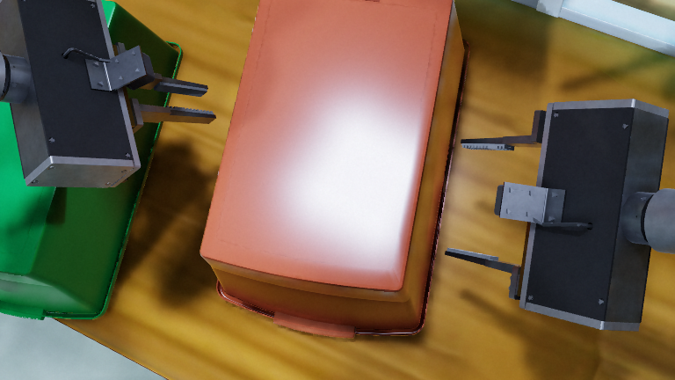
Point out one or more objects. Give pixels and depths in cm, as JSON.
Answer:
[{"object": "red plastic bin", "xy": [293, 170], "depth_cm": 67.3}]

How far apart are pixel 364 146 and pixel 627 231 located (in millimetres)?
244

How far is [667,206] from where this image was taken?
0.48 m

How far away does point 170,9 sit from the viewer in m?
0.89

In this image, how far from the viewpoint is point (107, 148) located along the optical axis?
58.6 cm

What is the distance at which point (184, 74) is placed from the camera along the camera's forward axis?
86.3cm

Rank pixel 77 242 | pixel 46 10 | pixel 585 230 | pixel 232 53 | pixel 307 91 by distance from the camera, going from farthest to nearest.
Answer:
1. pixel 232 53
2. pixel 77 242
3. pixel 307 91
4. pixel 46 10
5. pixel 585 230

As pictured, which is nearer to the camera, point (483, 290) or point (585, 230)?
point (585, 230)

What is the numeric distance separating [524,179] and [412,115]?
17.6 cm

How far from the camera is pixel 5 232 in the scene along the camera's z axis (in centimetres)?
69.8

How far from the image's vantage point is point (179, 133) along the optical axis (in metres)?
0.85

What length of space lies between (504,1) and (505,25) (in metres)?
0.03

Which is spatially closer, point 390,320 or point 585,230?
point 585,230

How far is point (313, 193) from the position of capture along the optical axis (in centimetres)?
66.5

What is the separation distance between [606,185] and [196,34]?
20.72 inches

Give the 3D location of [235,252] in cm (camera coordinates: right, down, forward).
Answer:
(-9.1, 5.5, 66.2)

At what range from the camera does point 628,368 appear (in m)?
0.72

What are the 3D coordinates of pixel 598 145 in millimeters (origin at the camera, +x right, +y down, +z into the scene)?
(187, -32, 534)
